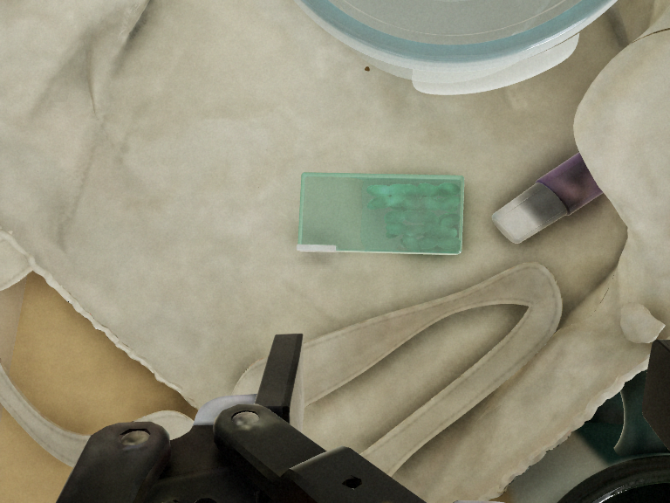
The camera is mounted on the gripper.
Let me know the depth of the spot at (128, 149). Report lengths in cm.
Roughly 31.0 centimeters
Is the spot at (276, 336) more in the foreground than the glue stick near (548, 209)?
Yes
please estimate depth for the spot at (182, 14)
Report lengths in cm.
Roughly 31.5 centimeters
